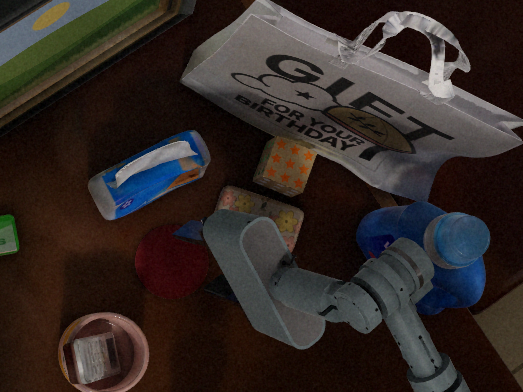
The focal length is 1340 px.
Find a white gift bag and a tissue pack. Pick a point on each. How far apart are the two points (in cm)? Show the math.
White gift bag: at (355, 97), depth ≈ 145.7 cm
Tissue pack: at (168, 174), depth ≈ 157.3 cm
Difference across the image ≈ 22.3 cm
Depth difference = 157.3 − 145.7 = 11.6 cm
Distance = √(difference across the image² + depth difference²) = √(22.3² + 11.6²) = 25.1 cm
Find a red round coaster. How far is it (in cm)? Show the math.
Position in the image: (157, 251)
Edge pixels: (142, 238), (198, 287)
Span in pixels = √((198 − 142)² + (287 − 238)²) = 74 px
Real span ≈ 9.3 cm
Depth = focal length × real span / span in pixels = 1340 × 9.3 / 74 = 168.4 cm
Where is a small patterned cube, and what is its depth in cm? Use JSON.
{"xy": [285, 177], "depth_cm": 163.3}
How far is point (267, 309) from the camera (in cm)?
142.0
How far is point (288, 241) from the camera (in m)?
1.661
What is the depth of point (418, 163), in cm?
162.2
